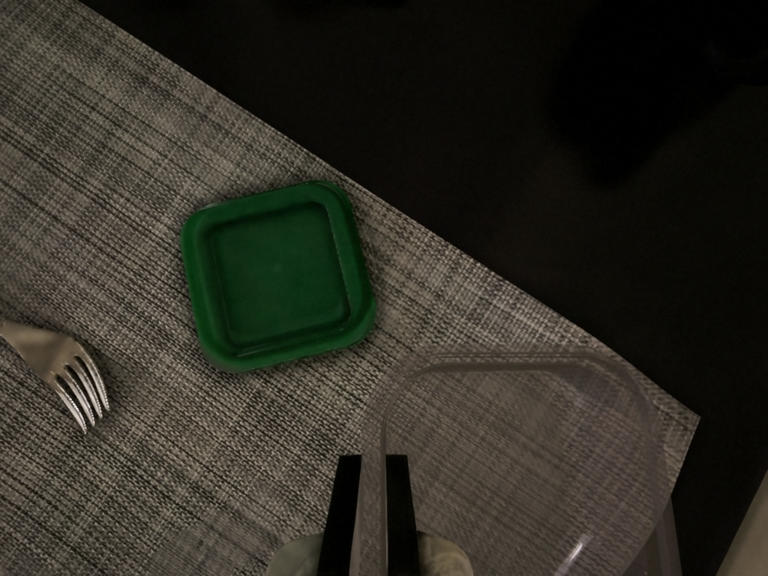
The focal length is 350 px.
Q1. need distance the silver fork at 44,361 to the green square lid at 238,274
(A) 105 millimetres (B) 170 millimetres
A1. (A) 105 millimetres

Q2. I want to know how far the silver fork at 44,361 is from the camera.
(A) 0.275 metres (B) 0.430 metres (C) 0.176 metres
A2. (C) 0.176 metres

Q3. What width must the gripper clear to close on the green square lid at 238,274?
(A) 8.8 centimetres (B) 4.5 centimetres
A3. (A) 8.8 centimetres

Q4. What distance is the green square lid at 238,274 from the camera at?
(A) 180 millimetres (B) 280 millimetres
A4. (A) 180 millimetres

